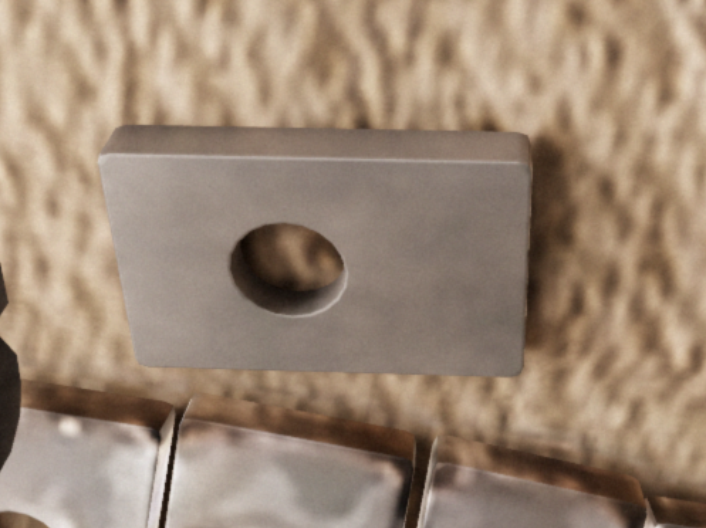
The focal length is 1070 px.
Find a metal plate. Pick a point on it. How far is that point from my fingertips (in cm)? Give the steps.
Where the fingertips would meet: pixel (372, 320), depth: about 8.3 cm
Metal plate: pixel (397, 229), depth: about 9.5 cm
Forward = object depth - fingertip depth = 9.5 - 8.3 = 1.2 cm
Right of the fingertips: about 0.1 cm
Down from the fingertips: about -0.6 cm
Total distance = sqrt(forward^2 + right^2 + down^2) = sqrt(1.2^2 + 0.1^2 + (-0.6)^2) = 1.3 cm
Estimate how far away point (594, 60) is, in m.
0.096
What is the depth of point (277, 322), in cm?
10.1
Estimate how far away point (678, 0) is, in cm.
9.5
